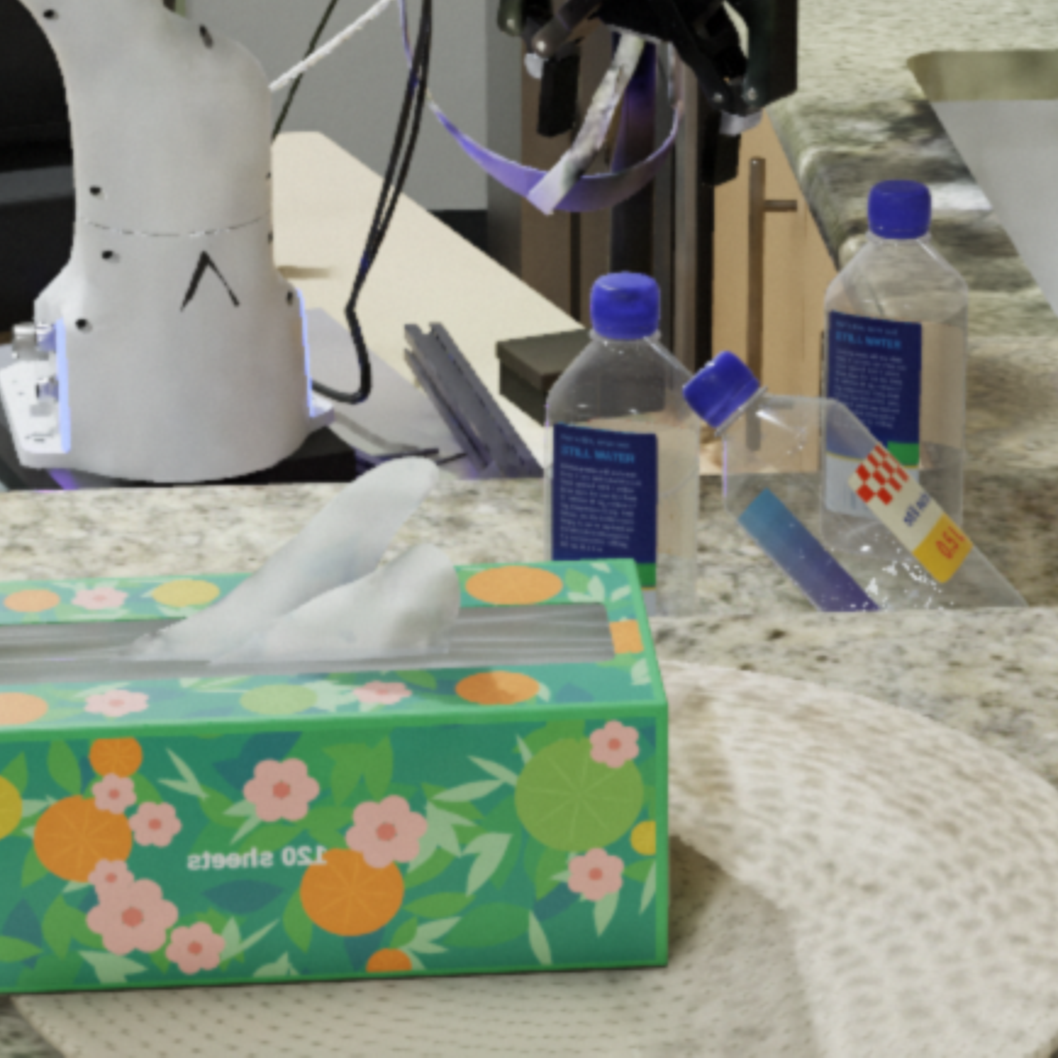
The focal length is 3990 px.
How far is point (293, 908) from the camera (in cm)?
124.1
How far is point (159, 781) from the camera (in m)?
1.223
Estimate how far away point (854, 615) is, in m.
1.560
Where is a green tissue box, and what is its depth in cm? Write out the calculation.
Pixel: (137, 798)
Edge pixels: (295, 650), (309, 984)
Size in pixels = √((309 − 295)² + (984 − 650)²) = 334 px
Physical size ≈ 10.5 cm
Distance = focal length × physical size ÷ size in pixels = 3990 × 10.5 ÷ 334 = 125.4 cm
